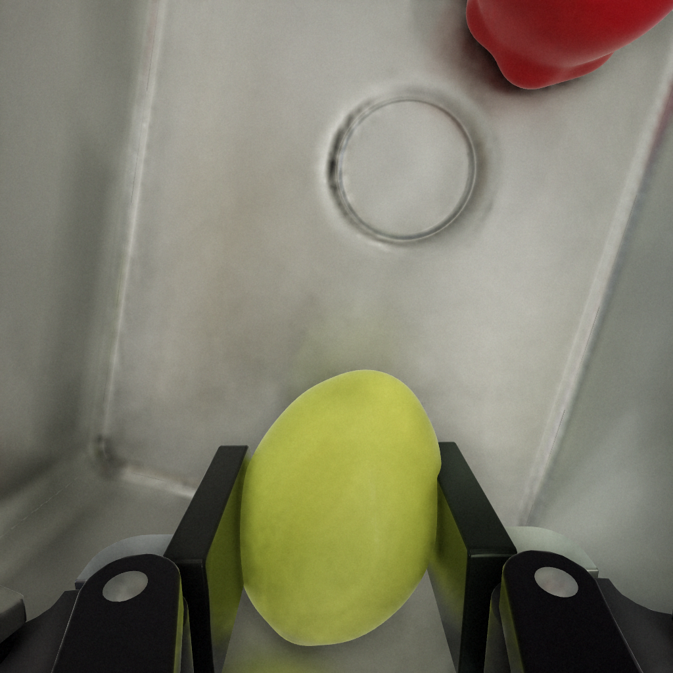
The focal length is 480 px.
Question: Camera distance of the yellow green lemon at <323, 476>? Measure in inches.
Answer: about 3.1 inches

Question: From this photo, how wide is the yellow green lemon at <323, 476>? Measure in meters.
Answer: about 0.035 meters

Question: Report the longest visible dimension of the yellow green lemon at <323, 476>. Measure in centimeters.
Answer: about 4.8 centimeters

